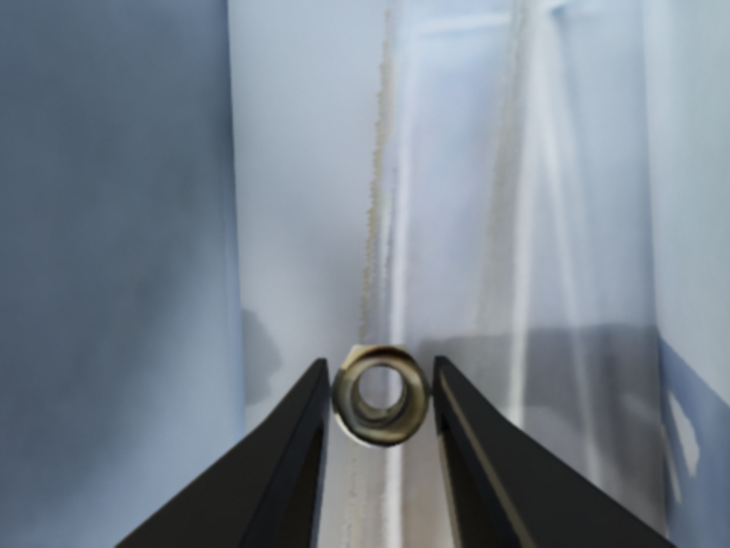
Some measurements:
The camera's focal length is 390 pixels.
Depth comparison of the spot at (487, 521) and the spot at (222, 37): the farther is the spot at (222, 37).
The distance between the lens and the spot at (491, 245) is 14.6 centimetres.
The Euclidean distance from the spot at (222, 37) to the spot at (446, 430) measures 16.1 centimetres.
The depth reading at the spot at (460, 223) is 14.7 centimetres.
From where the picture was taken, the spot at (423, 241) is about 14.7 centimetres away.
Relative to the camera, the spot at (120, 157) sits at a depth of 9.8 centimetres.
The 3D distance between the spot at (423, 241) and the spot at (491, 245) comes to 2.6 centimetres.
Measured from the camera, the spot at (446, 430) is 9.6 centimetres away.
